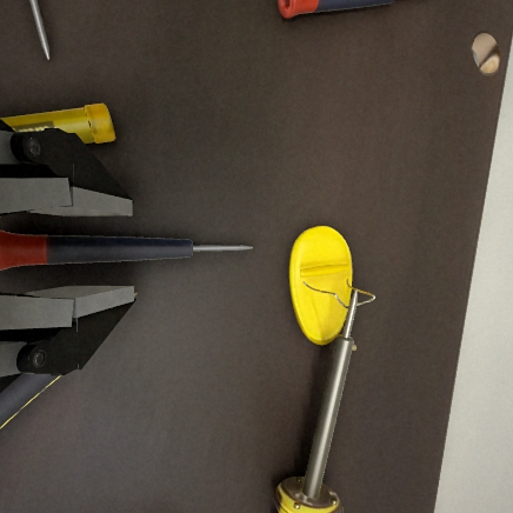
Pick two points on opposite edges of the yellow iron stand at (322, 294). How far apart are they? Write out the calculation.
Physical size ≈ 6.8 cm
Edges: (315, 227), (328, 343)
Size in the image = √((328 − 315)² + (343 − 227)²) = 117 px
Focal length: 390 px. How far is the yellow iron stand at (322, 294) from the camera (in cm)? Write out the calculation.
Distance from the camera = focal length × physical size / size in the image = 390 × 6.8 / 117 = 22.7 cm
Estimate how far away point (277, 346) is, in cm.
22.0
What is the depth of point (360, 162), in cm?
24.1
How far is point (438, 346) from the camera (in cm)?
27.0
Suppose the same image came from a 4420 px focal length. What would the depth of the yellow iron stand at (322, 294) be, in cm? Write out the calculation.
Distance from the camera = focal length × physical size / size in the image = 4420 × 6.8 / 117 = 256.9 cm
